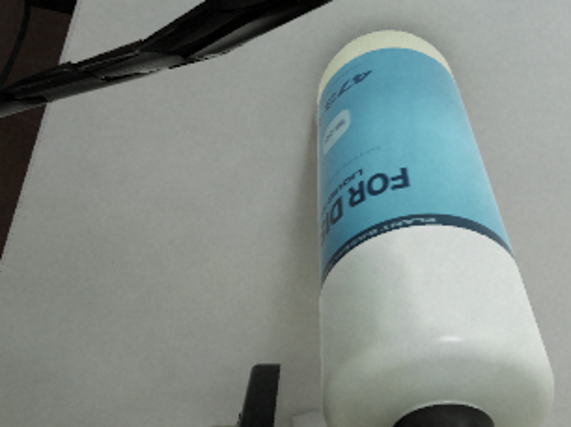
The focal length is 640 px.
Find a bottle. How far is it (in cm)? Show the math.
Pixel: (409, 155)
Endpoints: (319, 250), (511, 246)
Apparent size = sqrt((511 - 319)^2 + (250 - 246)^2) = 192 px
Actual size ≈ 5.7 cm
Depth = focal length * actual size / apparent size = 640 * 5.7 / 192 = 19.0 cm
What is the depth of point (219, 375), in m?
0.442
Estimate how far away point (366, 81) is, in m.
0.238
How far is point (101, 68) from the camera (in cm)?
12.0
